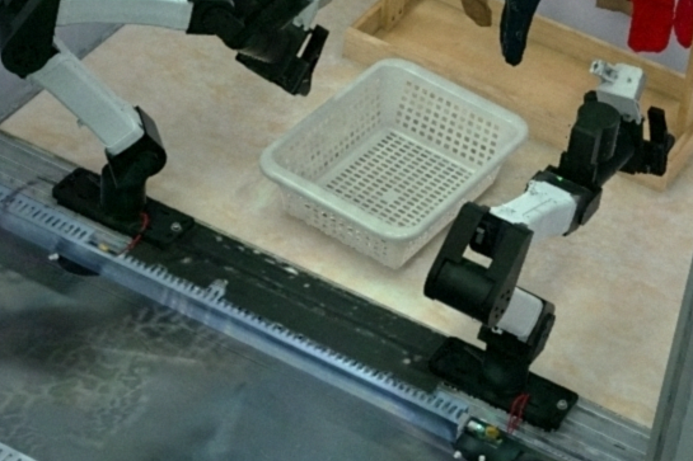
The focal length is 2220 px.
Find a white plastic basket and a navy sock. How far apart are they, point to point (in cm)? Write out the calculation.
White plastic basket: at (387, 75), depth: about 333.5 cm
Navy sock: at (518, 1), depth: about 312.6 cm
Offset across the image: about 22.5 cm
Depth offset = 333.5 - 312.6 = 20.9 cm
Total distance = sqrt(offset across the image^2 + depth offset^2) = sqrt(22.5^2 + 20.9^2) = 30.7 cm
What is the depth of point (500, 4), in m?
3.591
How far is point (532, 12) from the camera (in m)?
3.114
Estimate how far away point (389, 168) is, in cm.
329.8
